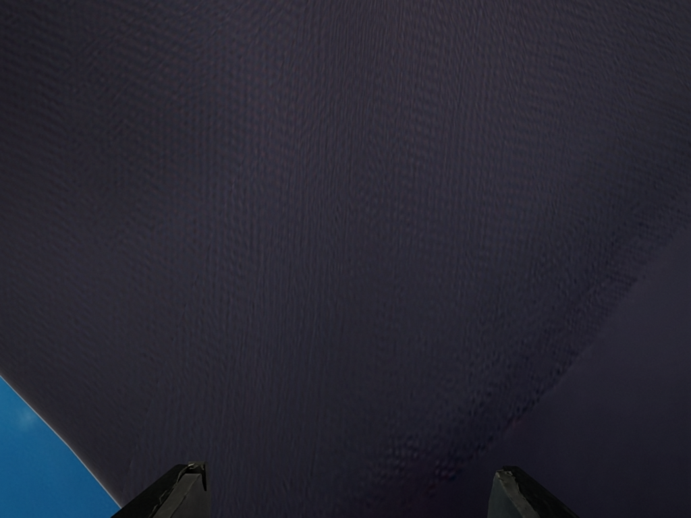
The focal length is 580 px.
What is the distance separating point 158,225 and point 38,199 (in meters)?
0.042

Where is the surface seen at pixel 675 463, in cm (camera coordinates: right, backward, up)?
(10.8, -19.1, -6.7)

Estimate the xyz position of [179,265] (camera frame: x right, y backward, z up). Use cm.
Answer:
(-5.2, -18.3, -0.2)

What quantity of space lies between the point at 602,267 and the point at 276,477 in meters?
0.127

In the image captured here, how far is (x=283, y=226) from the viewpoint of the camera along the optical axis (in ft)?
0.593

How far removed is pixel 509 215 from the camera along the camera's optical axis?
0.623ft

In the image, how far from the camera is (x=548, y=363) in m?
0.192

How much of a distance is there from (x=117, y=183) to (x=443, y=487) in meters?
0.142

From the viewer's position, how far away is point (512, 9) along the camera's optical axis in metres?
0.189

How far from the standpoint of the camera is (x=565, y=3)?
192 millimetres

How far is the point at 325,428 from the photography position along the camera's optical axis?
7.06 inches

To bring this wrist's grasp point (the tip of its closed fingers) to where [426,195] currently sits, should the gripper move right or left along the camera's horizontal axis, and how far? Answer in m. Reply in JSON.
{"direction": "right", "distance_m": 0.025}

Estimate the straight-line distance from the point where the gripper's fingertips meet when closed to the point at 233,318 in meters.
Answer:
0.095

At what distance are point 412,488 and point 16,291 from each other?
144 millimetres

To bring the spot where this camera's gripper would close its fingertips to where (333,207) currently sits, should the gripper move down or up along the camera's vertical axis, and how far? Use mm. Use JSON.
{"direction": "up", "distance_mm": 55}

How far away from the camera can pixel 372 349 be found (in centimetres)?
18.1

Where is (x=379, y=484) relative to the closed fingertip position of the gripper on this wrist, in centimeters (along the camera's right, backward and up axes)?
(1.0, -8.6, -3.1)

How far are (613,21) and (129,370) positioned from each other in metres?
0.197

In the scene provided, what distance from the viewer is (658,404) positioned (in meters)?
0.195

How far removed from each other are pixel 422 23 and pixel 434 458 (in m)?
0.138

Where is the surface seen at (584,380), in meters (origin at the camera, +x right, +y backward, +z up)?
(0.079, -0.194, -0.040)

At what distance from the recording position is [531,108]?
19.1cm
